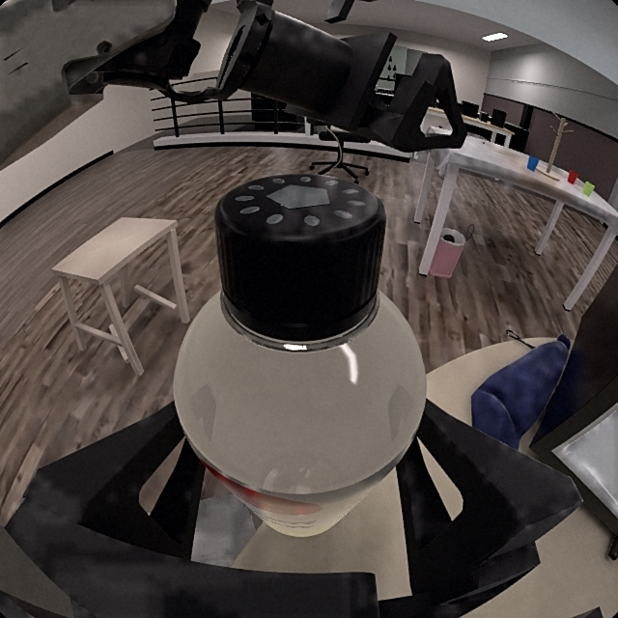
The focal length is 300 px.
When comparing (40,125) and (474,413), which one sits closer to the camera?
(40,125)

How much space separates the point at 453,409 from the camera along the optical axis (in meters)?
0.30

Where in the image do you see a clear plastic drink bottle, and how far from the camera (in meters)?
(283, 407), 0.052 meters

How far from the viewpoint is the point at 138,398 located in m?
1.05

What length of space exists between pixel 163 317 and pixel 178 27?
146.0 cm

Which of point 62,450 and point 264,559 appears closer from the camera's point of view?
point 264,559

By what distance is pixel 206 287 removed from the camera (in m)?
1.54

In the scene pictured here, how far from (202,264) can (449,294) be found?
4.740 feet

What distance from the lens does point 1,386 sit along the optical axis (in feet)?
3.17

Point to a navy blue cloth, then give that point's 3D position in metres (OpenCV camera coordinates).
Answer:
(513, 406), at (0.235, 0.112, 0.275)

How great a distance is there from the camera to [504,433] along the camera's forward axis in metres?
0.26

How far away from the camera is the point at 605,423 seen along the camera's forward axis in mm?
215

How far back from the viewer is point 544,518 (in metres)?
0.03

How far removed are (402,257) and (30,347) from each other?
7.647 ft

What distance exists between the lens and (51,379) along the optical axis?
1.05m

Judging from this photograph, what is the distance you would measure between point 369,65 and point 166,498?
0.722 feet

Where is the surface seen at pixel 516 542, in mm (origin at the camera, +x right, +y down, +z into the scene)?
(42, 47, 37)

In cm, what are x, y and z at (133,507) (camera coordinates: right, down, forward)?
(-4.0, 4.6, 5.0)

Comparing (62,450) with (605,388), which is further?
(62,450)
